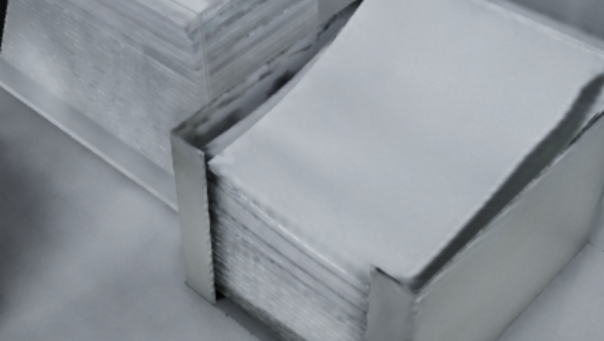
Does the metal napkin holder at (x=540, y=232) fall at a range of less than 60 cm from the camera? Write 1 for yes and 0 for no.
1
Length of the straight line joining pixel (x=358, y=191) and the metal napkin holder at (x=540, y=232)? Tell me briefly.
Roughly 8.8 cm in a straight line.
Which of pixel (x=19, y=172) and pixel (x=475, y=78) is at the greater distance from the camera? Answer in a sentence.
Pixel (x=19, y=172) is deeper.
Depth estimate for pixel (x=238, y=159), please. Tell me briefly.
40.9 cm, roughly.
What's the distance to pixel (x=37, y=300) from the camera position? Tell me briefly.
47.1 cm from the camera.
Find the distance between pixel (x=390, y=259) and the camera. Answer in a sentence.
It's 37.1 cm away.
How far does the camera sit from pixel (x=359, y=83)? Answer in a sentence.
It's 44.0 cm away.
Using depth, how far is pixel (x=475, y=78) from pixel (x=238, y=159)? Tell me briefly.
Around 11.7 cm, point to point.
